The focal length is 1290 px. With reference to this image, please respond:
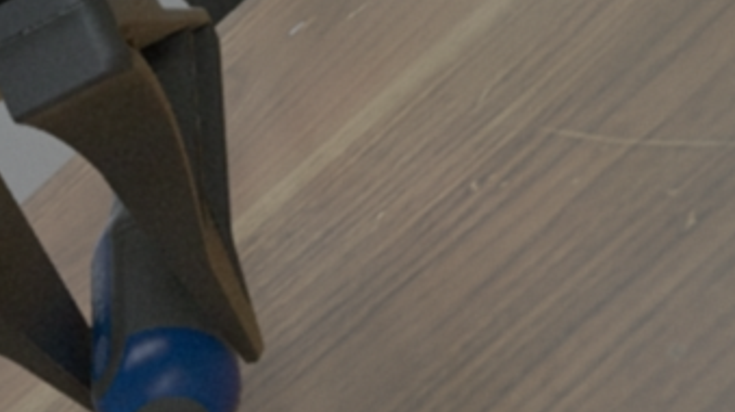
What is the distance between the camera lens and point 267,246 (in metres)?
0.440

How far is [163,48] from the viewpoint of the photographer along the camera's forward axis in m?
0.271

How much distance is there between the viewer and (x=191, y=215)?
25.3cm

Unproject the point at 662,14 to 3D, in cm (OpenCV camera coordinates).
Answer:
(8.9, -5.8, 40.3)

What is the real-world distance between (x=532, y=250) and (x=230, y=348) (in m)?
0.121

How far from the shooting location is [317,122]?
18.25 inches

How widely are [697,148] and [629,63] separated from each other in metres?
0.044

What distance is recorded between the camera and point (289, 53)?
497 mm

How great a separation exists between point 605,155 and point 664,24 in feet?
0.157

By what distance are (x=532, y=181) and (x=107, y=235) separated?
0.140 metres

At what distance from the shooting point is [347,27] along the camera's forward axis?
1.596ft

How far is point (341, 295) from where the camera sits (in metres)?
0.407

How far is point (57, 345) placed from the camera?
0.281m

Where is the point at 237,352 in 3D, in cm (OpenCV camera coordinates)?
(-2.9, 3.3, 29.0)

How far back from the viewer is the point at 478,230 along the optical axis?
392 millimetres

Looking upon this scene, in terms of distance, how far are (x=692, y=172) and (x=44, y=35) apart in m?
0.217

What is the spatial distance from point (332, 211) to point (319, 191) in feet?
0.040

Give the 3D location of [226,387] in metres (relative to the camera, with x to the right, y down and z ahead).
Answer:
(-0.031, 0.039, 0.279)

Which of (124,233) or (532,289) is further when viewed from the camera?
(532,289)
